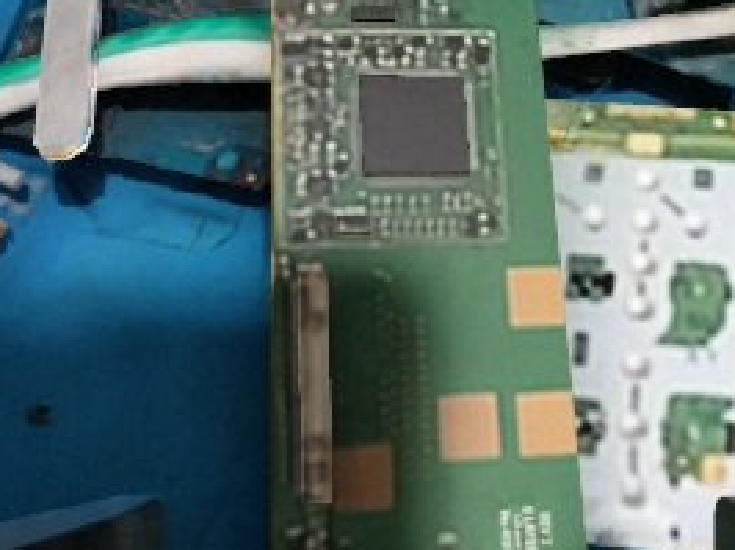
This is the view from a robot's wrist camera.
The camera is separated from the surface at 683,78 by 0.168 metres.
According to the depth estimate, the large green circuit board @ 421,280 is 0.137 metres from the camera.
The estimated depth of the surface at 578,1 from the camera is 0.158 metres.
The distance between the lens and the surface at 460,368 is 0.135 metres.
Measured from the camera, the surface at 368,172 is 0.138 metres away.
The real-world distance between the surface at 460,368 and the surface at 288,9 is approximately 0.056 metres.
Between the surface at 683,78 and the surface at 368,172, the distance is 0.064 metres.
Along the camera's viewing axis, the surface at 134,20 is 0.159 metres out.
